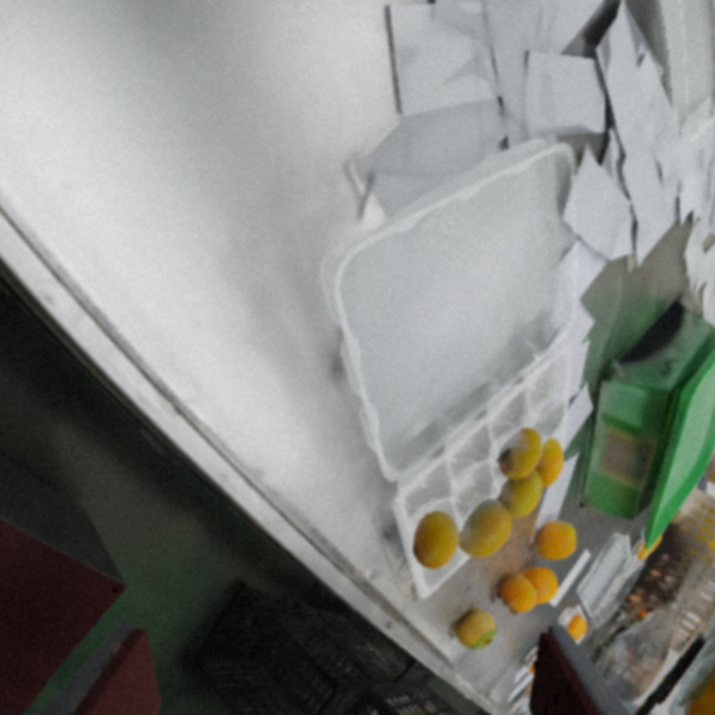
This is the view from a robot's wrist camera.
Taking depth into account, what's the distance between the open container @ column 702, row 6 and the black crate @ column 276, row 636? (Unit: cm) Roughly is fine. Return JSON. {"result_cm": 196}
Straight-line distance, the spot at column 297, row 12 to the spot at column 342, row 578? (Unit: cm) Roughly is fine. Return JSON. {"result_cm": 35}
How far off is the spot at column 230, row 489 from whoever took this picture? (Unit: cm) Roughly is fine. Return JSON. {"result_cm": 27}
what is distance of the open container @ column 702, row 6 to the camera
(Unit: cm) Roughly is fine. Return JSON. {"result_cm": 46}
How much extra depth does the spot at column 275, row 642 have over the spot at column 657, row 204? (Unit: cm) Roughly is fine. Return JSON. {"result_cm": 118}
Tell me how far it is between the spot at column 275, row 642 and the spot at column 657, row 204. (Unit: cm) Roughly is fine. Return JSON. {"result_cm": 175}
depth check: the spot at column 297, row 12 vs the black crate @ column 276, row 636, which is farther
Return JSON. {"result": "black crate @ column 276, row 636"}
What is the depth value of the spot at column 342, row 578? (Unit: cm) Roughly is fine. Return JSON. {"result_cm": 36}
